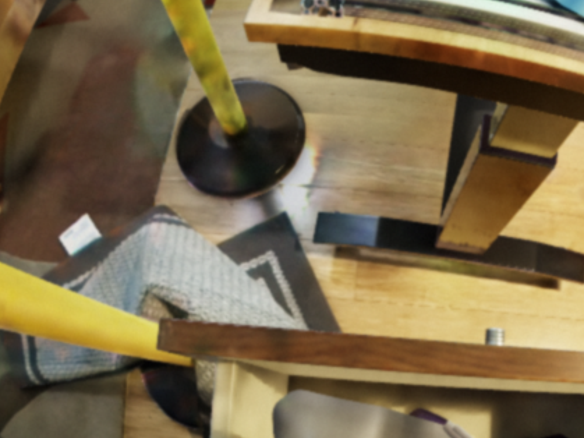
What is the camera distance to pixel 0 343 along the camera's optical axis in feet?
4.29

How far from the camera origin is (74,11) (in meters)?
1.67

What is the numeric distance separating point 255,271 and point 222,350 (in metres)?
1.01

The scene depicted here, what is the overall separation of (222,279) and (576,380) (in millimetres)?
901

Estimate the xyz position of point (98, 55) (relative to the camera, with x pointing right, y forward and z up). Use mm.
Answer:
(-642, 1572, 533)

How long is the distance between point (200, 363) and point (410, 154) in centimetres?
72.8

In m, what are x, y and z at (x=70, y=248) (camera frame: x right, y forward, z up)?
(-0.605, 1.338, -0.055)

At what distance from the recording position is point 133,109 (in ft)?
4.82

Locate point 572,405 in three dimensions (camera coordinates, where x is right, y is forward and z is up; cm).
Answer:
(22.4, 35.6, -14.9)

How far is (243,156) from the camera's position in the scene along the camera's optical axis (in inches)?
51.67

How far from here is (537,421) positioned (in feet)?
1.17

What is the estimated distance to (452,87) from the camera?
49.2cm

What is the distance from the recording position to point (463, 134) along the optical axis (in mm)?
1140

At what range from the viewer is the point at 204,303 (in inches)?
38.06

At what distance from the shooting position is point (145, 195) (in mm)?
1366
